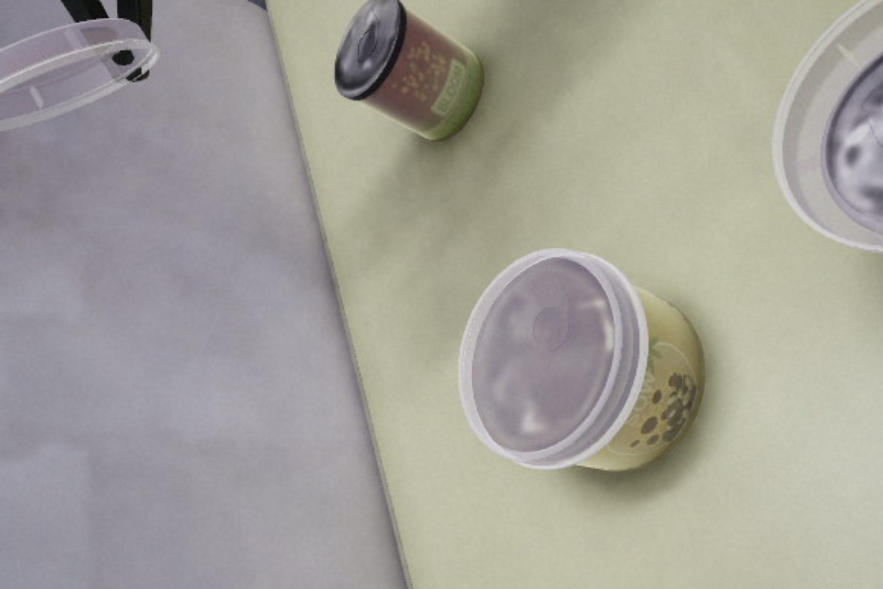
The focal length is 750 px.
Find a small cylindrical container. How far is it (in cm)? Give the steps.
Pixel: (402, 47)
Edge pixels: (345, 30), (471, 114)
Span in pixels = √((471 − 345)² + (114 − 30)²) = 151 px
True span ≈ 8.3 cm
Distance from the camera = focal length × true span ÷ span in pixels = 750 × 8.3 ÷ 151 = 41.2 cm
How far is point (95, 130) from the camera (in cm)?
42.6
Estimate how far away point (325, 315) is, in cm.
46.8
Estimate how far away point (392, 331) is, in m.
0.437
